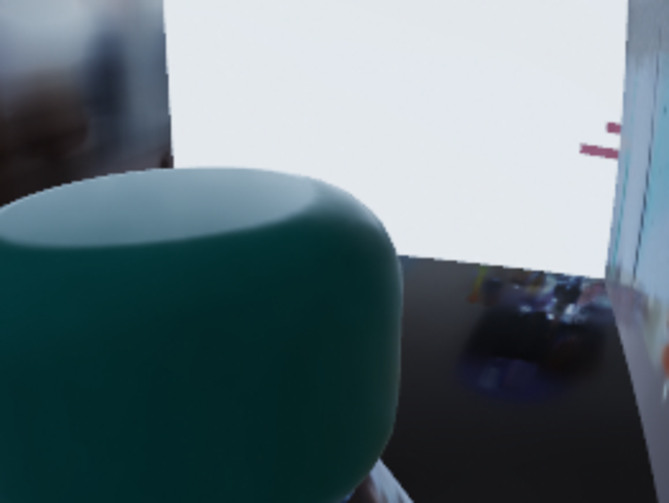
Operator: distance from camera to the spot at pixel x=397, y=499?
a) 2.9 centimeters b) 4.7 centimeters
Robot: b
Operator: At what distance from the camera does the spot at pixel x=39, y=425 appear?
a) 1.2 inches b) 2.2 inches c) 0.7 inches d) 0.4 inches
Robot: a
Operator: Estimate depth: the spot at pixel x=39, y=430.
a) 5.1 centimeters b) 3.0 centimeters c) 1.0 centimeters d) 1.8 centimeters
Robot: b
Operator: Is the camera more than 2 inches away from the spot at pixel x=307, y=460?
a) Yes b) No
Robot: b
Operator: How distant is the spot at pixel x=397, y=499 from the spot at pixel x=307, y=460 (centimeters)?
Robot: 1.6 centimeters
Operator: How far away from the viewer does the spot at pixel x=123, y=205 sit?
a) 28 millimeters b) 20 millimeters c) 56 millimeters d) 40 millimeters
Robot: d
